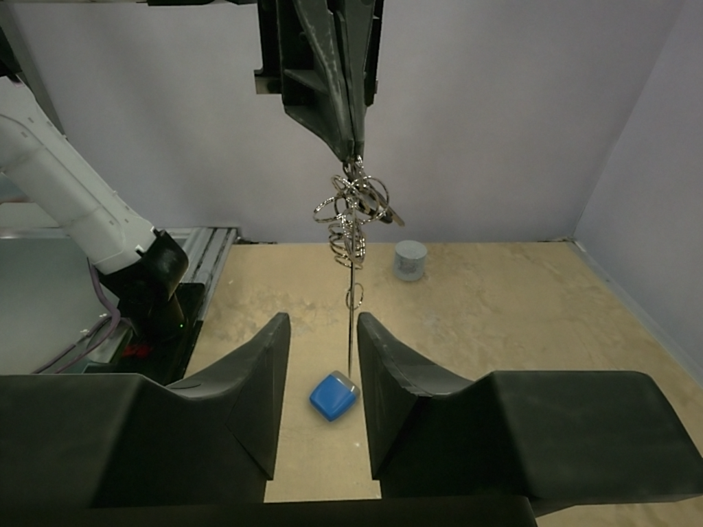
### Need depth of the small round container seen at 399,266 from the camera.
Around 24.8 inches.

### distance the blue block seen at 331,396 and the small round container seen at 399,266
Around 10.8 inches.

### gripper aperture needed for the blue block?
Around 2.1 inches.

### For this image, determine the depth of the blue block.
Around 17.0 inches.

